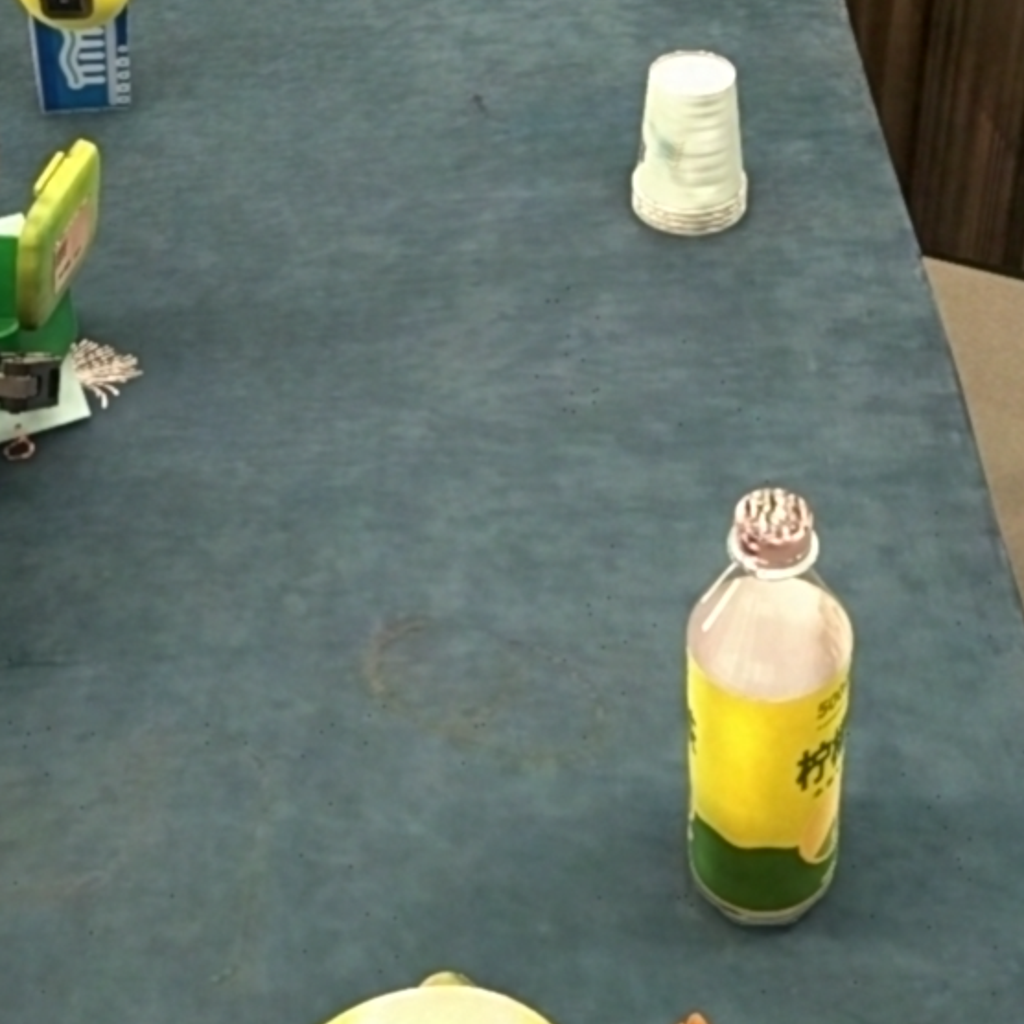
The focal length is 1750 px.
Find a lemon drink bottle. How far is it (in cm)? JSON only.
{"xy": [765, 676], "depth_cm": 62.4}
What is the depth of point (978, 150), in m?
1.723
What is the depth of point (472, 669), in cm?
81.6
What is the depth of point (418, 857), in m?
0.736
